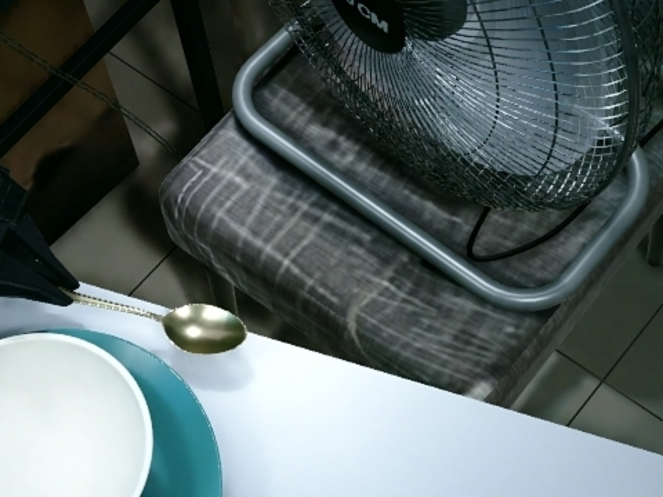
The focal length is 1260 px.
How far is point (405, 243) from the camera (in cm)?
128.4
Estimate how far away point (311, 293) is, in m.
1.292
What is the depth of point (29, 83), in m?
1.604
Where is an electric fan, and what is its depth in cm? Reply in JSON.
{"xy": [522, 53], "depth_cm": 103.3}
